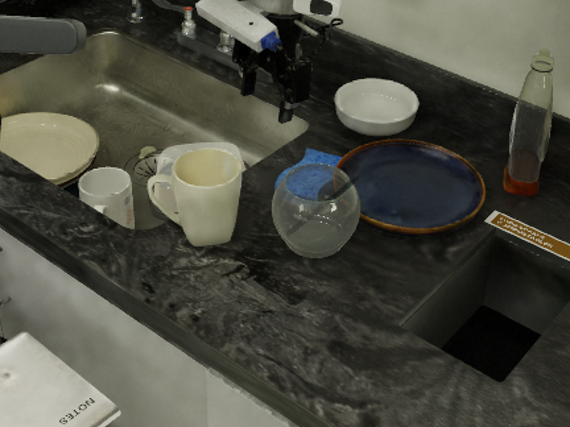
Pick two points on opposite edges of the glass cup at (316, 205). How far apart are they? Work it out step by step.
Physical size ≈ 13.0 cm
Edge pixels: (316, 163), (316, 258)
Size in pixels = 258 − 163 = 95 px
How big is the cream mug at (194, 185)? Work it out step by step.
Physical size ≈ 13.2 cm
Edge pixels: (194, 148), (194, 246)
Size in pixels = 246 − 148 = 98 px
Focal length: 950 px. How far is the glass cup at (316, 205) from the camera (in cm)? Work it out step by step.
Depth = focal length × physical size ÷ size in pixels = 950 × 13.0 ÷ 95 = 130.0 cm
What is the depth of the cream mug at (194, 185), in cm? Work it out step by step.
Depth = focal length × physical size ÷ size in pixels = 950 × 13.2 ÷ 98 = 128.0 cm
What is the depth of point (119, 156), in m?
1.73
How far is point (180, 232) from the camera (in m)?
1.32
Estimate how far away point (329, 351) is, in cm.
114.7
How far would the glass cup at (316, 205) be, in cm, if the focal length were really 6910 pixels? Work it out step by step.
Depth = focal length × physical size ÷ size in pixels = 6910 × 13.0 ÷ 95 = 945.6 cm
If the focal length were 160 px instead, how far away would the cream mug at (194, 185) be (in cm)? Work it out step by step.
Depth = focal length × physical size ÷ size in pixels = 160 × 13.2 ÷ 98 = 21.6 cm
